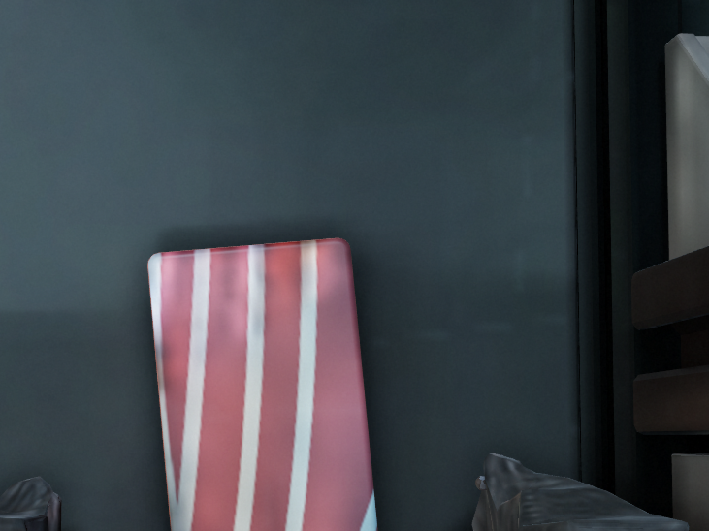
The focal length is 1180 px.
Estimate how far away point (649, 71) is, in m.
0.146
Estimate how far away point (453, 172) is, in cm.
16.3
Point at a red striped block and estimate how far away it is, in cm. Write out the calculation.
Location: (293, 434)
Edge pixels: (168, 507), (374, 489)
Span in pixels = √((374 - 168)² + (507 - 489)²) = 207 px
Physical span ≈ 2.6 cm
Depth = focal length · physical span / span in pixels = 1180 · 2.6 / 207 = 14.8 cm
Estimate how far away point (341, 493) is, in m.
0.148
